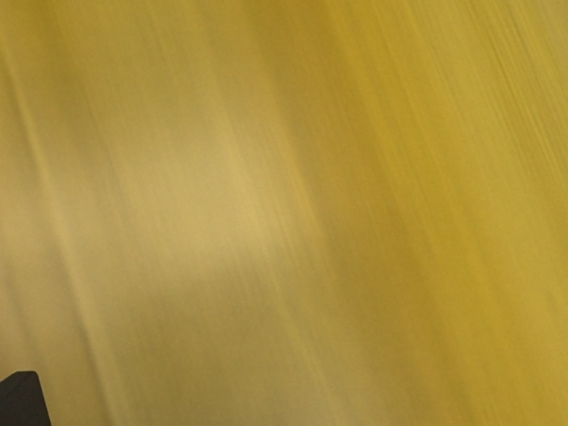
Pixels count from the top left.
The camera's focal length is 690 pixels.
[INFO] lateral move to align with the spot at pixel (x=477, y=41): Right by 6.5 cm.
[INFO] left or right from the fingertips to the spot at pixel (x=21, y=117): Left.
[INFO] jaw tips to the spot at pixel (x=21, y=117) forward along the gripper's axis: 11.4 cm.
